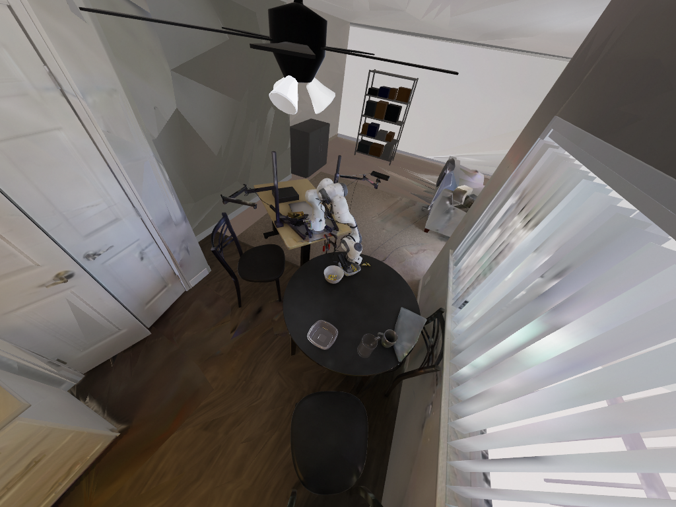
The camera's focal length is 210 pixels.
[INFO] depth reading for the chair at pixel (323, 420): 1.3m
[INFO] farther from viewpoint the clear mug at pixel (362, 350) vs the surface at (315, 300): The surface at (315, 300)
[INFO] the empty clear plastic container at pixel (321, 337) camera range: 1.4m
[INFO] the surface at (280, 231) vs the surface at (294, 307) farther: The surface at (280, 231)
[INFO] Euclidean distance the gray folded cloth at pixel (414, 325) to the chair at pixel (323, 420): 0.9m
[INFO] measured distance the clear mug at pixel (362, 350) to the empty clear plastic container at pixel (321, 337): 0.3m
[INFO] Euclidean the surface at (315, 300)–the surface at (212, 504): 1.4m
